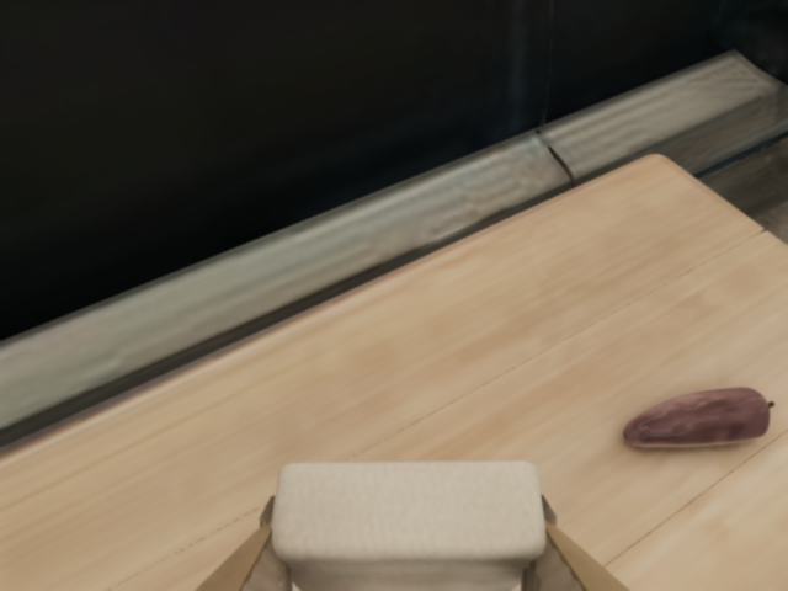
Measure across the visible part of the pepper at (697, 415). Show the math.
Physical size ≈ 3.8 cm
Opposite edges: (695, 393), (701, 445)
Apparent size = √((701 - 695)² + (445 - 393)²) = 52 px
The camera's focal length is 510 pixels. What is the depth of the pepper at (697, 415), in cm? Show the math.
Distance from the camera = focal length × physical size / apparent size = 510 × 3.8 / 52 = 37.3 cm
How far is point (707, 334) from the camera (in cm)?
45.2
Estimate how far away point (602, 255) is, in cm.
50.7
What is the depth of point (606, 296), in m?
0.479
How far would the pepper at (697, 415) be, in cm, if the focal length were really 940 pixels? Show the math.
Distance from the camera = focal length × physical size / apparent size = 940 × 3.8 / 52 = 68.7 cm
